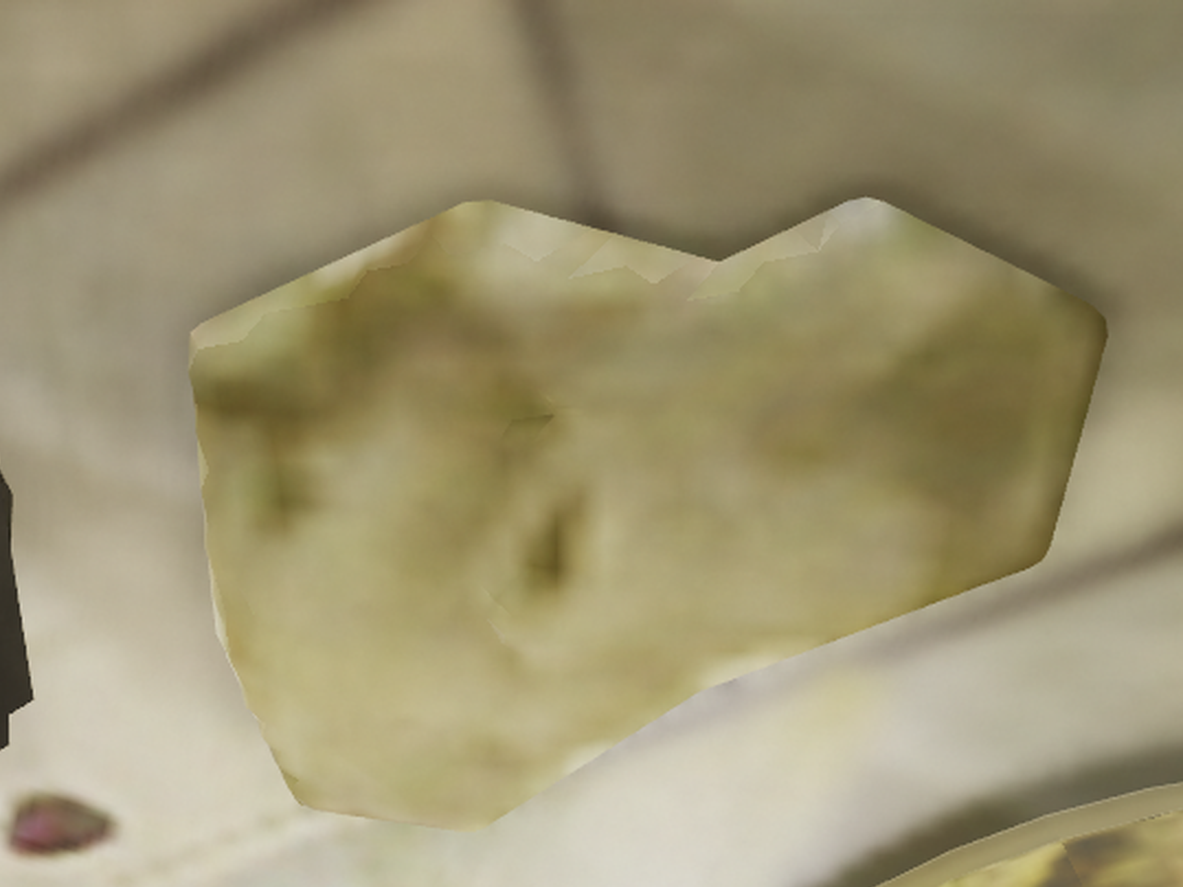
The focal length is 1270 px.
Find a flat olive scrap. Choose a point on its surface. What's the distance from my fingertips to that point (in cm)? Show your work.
Where the fingertips would meet: pixel (614, 556), depth ≈ 8.2 cm
Flat olive scrap: pixel (407, 464), depth ≈ 9.4 cm
Ahead = object depth - fingertip depth = 9.4 - 8.2 = 1.2 cm
Right of the fingertips ≈ -1.5 cm
Down from the fingertips ≈ -0.7 cm
Total distance = √(ahead² + right² + down²) = √(1.2² + (-1.5)² + (-0.7)²) = 2.0 cm
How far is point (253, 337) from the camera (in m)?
0.092
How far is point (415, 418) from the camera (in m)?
0.093
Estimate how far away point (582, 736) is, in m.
0.109
